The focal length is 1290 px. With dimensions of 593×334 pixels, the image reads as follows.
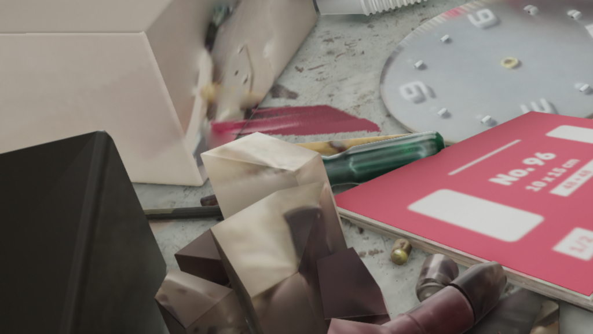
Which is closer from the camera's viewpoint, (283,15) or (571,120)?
(571,120)

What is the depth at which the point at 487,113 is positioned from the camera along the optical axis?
2.941ft

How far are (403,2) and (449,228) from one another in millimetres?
293

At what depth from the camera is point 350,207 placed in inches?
33.12

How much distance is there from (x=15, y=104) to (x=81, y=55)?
0.089 meters

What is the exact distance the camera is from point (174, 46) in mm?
882

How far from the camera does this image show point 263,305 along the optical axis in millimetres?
721

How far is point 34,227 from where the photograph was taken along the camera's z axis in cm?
72.3

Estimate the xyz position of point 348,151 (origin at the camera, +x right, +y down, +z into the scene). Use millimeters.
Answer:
(35, -11, 870)

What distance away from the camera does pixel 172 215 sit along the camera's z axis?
2.945ft

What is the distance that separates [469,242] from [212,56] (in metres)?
0.251

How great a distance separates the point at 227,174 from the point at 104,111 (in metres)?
0.134

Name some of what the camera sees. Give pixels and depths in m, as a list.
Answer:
- small brass-yellow cylinder [400,246]: 0.797 m
- dark rod [150,217]: 0.903 m

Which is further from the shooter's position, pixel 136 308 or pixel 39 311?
pixel 136 308

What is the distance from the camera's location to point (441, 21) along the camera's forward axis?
101.1 centimetres

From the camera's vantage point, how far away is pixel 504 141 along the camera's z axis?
0.839m

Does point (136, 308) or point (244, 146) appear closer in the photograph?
point (136, 308)

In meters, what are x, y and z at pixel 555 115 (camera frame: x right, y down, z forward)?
(0.168, -0.034, 0.841)
